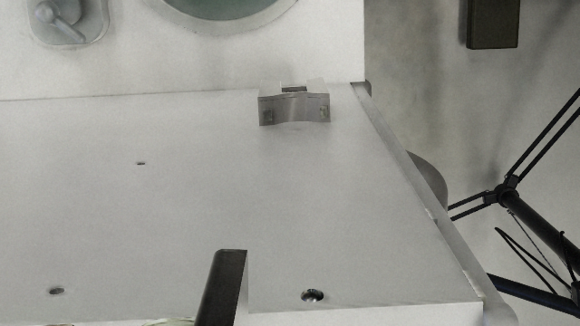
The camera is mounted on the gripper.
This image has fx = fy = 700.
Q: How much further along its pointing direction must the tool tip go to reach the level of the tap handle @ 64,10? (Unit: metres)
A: 0.356 metres
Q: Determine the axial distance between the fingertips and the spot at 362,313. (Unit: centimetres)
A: 2.8 centimetres
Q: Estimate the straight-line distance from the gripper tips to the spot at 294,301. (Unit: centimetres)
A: 5.3 centimetres
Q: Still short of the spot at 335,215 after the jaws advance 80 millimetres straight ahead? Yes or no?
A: yes
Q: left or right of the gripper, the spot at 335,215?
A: left
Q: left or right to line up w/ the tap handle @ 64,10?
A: left
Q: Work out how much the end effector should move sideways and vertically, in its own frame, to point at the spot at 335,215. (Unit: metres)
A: 0.016 metres left / 0.030 metres down
